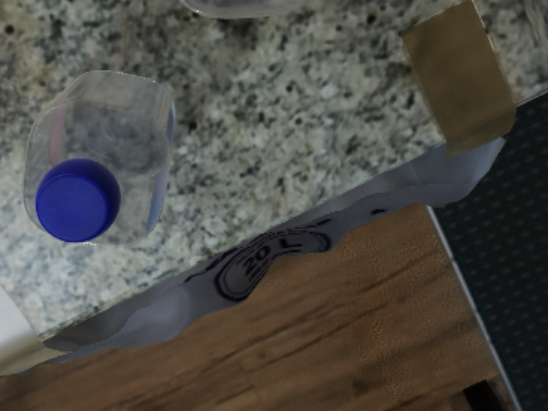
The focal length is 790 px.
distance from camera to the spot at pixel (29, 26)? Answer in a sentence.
The z-distance from the camera to the spot at pixel (29, 26) is 0.448 m.
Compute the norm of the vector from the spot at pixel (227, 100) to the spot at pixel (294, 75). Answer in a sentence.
The straight-line distance between the spot at pixel (227, 100) and the spot at pixel (294, 75) is 0.042 m.
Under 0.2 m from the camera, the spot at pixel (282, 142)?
Nope
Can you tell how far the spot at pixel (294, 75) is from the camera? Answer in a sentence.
The spot at pixel (294, 75) appears at a camera distance of 0.468 m.
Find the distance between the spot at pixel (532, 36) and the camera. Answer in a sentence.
From where the picture was taken, the spot at pixel (532, 36) is about 0.473 m away.
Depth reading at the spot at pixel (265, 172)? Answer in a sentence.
The spot at pixel (265, 172) sits 0.482 m from the camera.
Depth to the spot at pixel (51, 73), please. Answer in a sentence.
Seen from the camera, the spot at pixel (51, 73) lies at a depth of 0.456 m.
